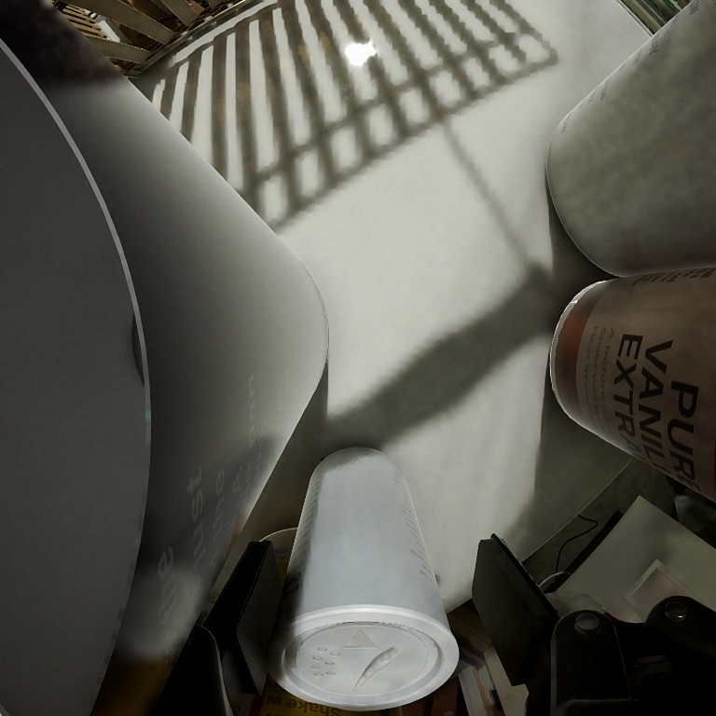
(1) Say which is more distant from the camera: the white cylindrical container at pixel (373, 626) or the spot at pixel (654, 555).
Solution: spot at pixel (654, 555)
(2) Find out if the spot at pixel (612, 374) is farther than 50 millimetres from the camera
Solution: yes
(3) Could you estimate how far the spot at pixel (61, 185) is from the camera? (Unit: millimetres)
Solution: 60
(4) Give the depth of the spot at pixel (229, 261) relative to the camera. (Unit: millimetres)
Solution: 30
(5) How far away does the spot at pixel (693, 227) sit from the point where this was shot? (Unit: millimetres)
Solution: 72
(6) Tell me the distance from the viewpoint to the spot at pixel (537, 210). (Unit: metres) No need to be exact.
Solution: 0.13
